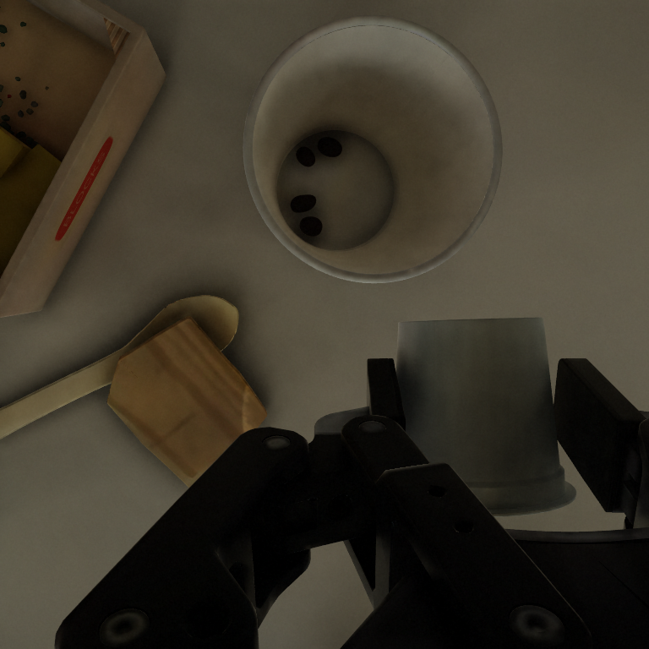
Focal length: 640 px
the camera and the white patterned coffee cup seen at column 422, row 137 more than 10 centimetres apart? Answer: yes
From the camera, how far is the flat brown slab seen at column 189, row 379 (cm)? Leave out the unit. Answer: 31
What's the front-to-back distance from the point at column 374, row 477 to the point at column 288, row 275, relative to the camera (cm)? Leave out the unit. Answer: 22
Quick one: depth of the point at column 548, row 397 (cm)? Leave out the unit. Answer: 16
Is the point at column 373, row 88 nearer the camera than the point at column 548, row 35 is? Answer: yes
